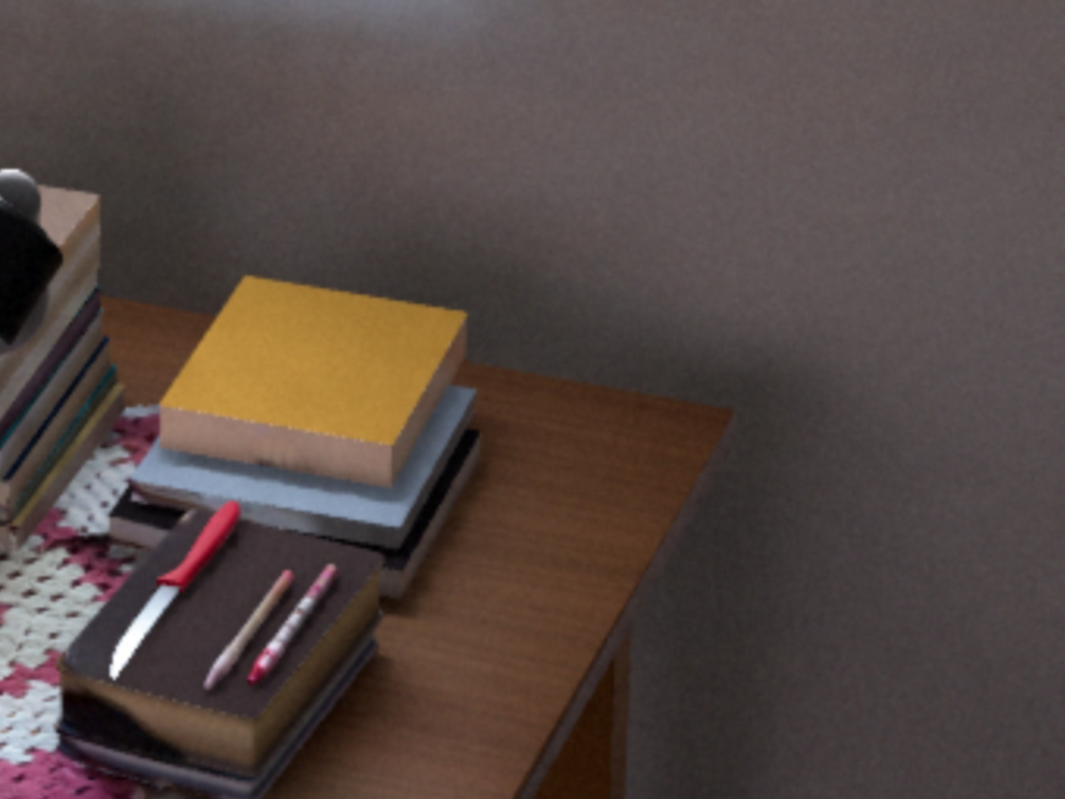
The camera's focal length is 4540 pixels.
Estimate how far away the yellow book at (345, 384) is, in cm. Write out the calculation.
Real size ≈ 17.8 cm
Edges: (191, 358), (438, 401)
Apparent size = √((438 - 191)² + (401 - 358)²) = 251 px
Depth = focal length × real size / apparent size = 4540 × 17.8 / 251 = 322.0 cm
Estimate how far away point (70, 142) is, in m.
3.569
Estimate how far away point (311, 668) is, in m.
2.949
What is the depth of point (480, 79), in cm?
343.0
